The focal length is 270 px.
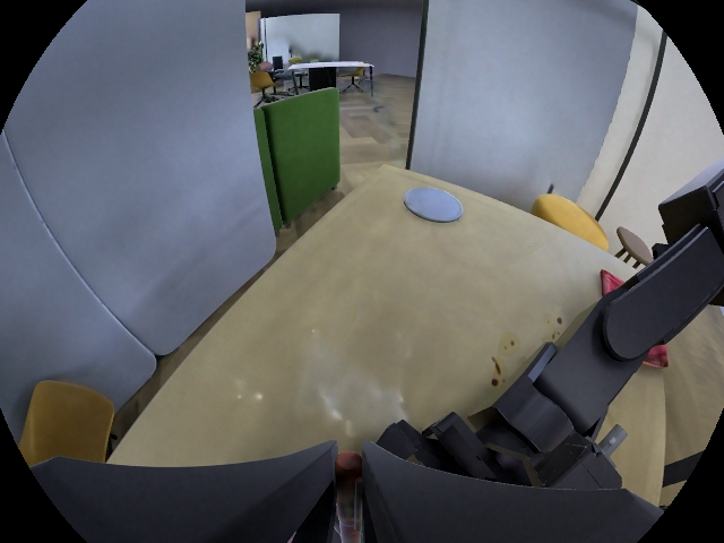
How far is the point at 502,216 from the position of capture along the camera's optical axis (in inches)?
16.17

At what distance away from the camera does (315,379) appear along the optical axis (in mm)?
222

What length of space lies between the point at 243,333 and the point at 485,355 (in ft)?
0.812

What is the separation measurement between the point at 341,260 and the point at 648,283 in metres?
0.309

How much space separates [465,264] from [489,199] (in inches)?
7.89

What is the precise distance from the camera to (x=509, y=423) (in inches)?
4.55

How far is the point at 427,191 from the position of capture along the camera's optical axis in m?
0.435

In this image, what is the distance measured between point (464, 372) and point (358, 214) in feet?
0.865

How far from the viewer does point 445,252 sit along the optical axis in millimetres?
340

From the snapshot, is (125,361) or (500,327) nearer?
(500,327)

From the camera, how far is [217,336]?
24.4cm

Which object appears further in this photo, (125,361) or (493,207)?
(125,361)

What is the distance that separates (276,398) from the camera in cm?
20.7

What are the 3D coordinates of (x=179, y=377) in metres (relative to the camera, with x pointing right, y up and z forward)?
(-0.182, -0.106, 0.208)

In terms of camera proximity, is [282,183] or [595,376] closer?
[595,376]

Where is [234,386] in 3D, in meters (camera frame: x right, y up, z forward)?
(-0.117, -0.106, 0.211)

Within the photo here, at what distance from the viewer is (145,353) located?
0.811 m
